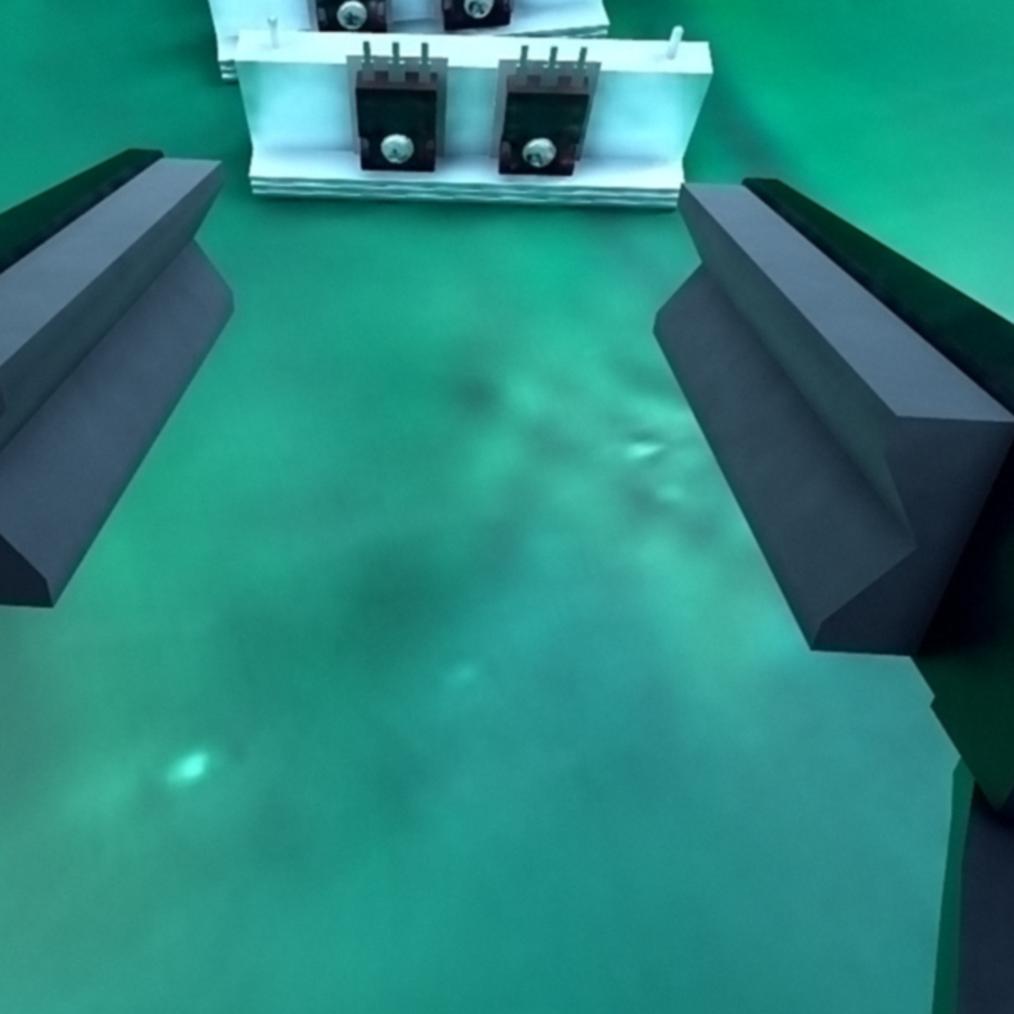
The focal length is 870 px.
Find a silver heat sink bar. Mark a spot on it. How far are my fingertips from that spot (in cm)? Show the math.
Where the fingertips would meet: pixel (447, 237), depth ~ 11.5 cm
Silver heat sink bar: pixel (375, 143), depth ~ 18.0 cm
Forward = object depth - fingertip depth = 18.0 - 11.5 = 6.5 cm
Right of the fingertips ~ -1.3 cm
Down from the fingertips ~ -3.8 cm
Total distance = sqrt(forward**2 + right**2 + down**2) = sqrt(6.5**2 + (-1.3)**2 + (-3.8)**2) = 7.6 cm
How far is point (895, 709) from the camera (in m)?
0.14
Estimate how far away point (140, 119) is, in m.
0.20
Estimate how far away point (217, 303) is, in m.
0.11
